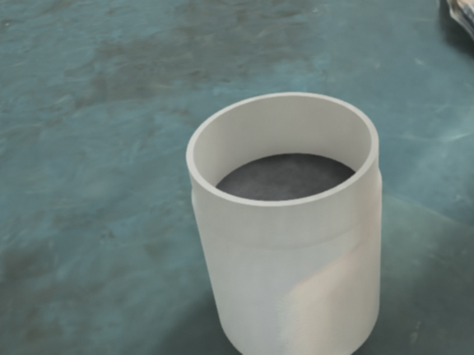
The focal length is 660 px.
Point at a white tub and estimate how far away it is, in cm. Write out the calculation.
Pixel: (266, 274)
Opposite edges: (196, 223), (381, 223)
Size in the image = 381 - 196 = 185 px
Actual size ≈ 5.1 cm
Depth = focal length * actual size / size in the image = 660 * 5.1 / 185 = 18.2 cm
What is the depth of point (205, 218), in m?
0.18
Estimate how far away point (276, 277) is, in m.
0.18
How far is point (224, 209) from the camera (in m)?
0.17
